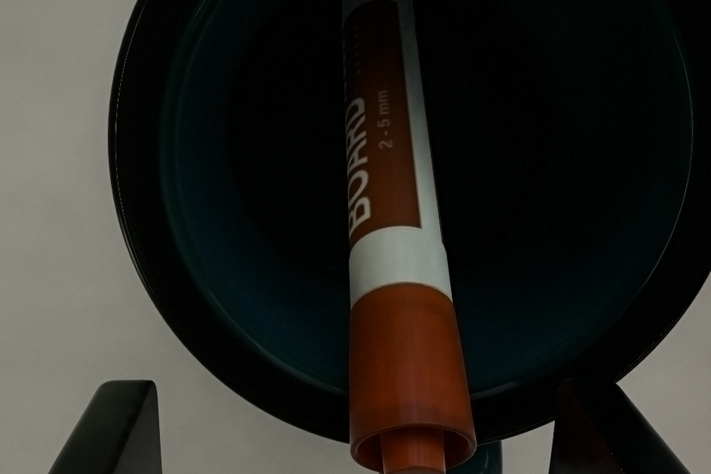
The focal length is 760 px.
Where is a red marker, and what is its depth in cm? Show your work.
Location: (389, 198)
Edge pixels: (346, 155), (432, 151)
Size in pixels = sqrt((432 - 346)**2 + (155 - 151)**2) = 86 px
Actual size ~ 1.7 cm
Depth = focal length * actual size / size in pixels = 760 * 1.7 / 86 = 15.0 cm
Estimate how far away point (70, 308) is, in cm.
22.9
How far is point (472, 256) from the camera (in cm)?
20.9
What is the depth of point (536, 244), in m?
0.181
